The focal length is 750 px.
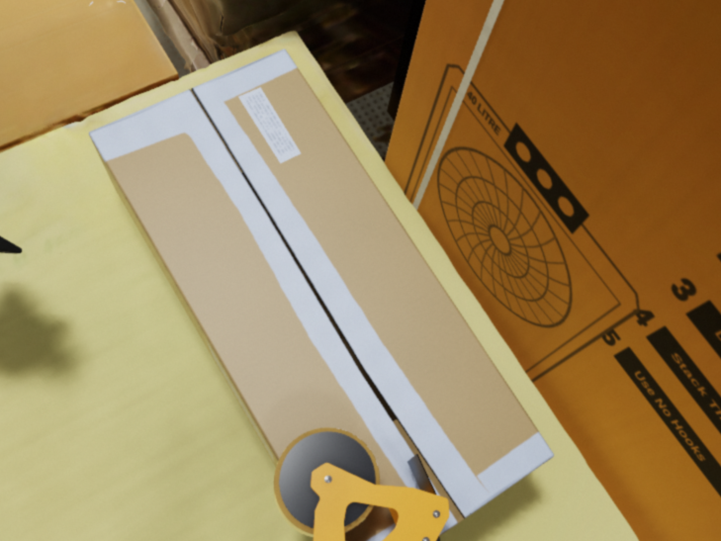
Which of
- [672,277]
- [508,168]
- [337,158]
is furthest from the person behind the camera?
[337,158]

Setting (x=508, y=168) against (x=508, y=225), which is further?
(x=508, y=225)

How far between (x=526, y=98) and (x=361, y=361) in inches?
13.07

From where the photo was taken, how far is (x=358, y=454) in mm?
724

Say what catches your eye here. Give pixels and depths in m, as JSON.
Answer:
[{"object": "brown cardboard box", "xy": [371, 329], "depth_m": 0.846}, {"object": "orange tape dispenser gun", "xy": [318, 495], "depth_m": 0.703}]

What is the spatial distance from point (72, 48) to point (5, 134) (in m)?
0.216

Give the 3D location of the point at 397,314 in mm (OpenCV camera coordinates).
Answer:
(42, 50, 855)

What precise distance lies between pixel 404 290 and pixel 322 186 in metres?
0.159

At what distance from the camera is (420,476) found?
74.8cm

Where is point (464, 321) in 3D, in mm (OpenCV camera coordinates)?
(120, 59, 859)

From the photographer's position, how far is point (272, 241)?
871mm

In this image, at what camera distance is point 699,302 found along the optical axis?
63.1cm

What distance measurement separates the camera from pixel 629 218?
0.656 m

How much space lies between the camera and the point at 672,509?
0.872 metres

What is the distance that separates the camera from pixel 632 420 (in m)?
0.844

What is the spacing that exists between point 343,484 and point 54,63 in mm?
1139

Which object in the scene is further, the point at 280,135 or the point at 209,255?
the point at 280,135

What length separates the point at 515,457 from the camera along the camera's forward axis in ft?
2.661
